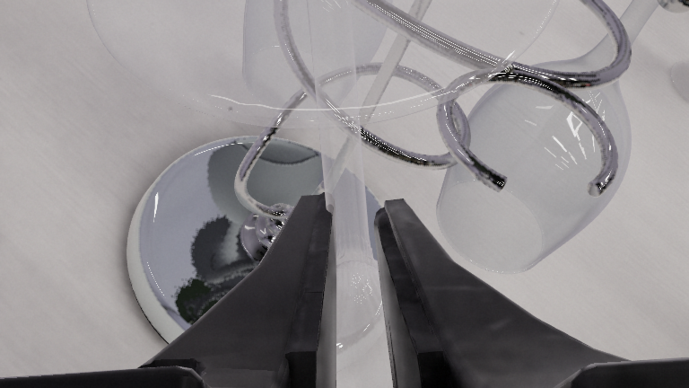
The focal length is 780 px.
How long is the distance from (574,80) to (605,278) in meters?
0.30

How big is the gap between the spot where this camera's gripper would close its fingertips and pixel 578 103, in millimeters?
96

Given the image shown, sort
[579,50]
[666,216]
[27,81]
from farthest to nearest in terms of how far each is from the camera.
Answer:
[579,50] → [666,216] → [27,81]

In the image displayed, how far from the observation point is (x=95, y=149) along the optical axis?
445mm

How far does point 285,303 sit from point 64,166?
0.37m

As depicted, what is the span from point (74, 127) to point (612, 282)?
1.130 feet

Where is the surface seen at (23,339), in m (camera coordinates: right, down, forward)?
(-0.154, 0.069, 0.373)

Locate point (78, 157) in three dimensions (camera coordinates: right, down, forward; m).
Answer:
(-0.150, -0.020, 0.439)

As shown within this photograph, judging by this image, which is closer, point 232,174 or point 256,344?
point 256,344

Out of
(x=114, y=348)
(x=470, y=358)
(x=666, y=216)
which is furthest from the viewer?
(x=666, y=216)

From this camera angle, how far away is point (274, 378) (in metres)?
0.07

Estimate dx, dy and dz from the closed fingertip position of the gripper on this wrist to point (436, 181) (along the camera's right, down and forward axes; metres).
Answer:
(0.059, -0.007, 0.362)

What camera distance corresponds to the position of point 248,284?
10.1 cm

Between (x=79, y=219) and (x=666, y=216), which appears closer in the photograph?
(x=79, y=219)

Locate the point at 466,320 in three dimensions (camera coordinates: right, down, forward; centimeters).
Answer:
(1.4, 1.4, 8.8)

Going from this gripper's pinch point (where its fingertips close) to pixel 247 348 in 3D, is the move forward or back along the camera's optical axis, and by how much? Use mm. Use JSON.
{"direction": "back", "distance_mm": 61}

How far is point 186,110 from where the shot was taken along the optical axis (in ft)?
1.57

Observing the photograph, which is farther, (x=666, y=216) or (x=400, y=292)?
(x=666, y=216)

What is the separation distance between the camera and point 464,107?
1.812ft

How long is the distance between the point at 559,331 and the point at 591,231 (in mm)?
459

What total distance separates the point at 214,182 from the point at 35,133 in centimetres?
10.7

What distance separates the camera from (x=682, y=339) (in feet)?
1.60

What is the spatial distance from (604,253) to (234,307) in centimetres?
45.6

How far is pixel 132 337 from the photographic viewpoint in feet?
1.27

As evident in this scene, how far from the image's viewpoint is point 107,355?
38.0 centimetres

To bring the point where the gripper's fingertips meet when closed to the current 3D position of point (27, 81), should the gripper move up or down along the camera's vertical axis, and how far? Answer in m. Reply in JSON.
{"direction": "up", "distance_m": 0.066}

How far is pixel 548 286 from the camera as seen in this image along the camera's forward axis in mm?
482
